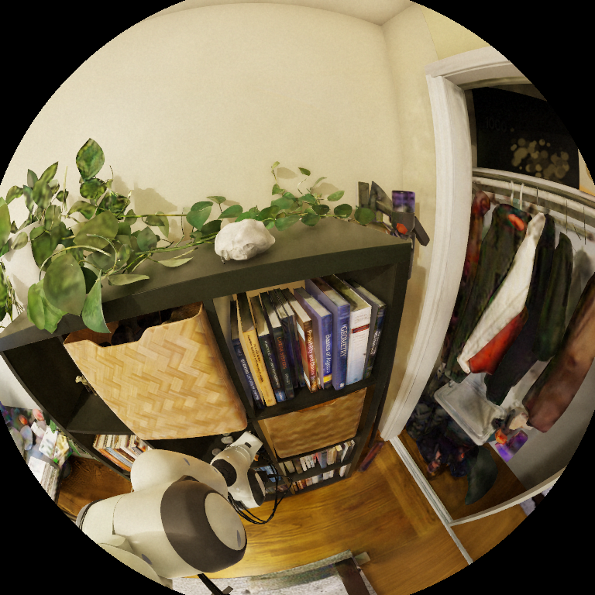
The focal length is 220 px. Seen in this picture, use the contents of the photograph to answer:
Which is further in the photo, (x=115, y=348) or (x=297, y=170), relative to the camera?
(x=297, y=170)

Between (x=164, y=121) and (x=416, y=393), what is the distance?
5.321 feet

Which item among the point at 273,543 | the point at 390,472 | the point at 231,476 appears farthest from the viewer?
the point at 390,472

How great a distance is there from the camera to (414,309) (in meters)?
0.869

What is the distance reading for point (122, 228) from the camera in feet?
1.114

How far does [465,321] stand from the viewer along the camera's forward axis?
85.2 cm

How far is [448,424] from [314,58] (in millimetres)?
2034

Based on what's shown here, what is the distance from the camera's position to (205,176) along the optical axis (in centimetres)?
55.3

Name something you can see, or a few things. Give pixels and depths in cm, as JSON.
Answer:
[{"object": "yellow book", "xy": [256, 357], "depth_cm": 42.6}]

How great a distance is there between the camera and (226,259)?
34.8 cm

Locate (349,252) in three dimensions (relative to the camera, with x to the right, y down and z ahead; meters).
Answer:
(0.086, -0.075, 0.349)

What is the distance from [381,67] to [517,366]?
1.336 meters

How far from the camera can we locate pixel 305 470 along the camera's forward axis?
0.864 m

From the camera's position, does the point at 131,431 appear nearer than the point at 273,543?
Yes

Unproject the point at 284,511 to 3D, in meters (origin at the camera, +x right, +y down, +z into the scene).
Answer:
(-0.079, 1.318, 0.887)

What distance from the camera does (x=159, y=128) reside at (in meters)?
0.430

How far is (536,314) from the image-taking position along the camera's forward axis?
17.67 inches

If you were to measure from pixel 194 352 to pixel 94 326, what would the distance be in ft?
0.585
